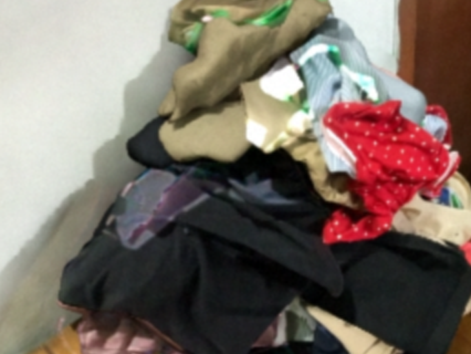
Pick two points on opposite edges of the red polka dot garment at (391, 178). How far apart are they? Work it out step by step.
Real size ≈ 15.8 cm
Opposite edges: (391, 100), (391, 222)
Size in the image = 222 - 100 = 122 px
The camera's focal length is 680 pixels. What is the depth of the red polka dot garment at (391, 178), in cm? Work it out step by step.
Distance = focal length × real size / size in the image = 680 × 15.8 / 122 = 88.1 cm
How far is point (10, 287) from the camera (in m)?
0.930
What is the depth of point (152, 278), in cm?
84.8
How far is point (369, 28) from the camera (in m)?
1.152
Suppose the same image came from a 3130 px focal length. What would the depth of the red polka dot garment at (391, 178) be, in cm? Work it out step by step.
Distance = focal length × real size / size in the image = 3130 × 15.8 / 122 = 405.4 cm
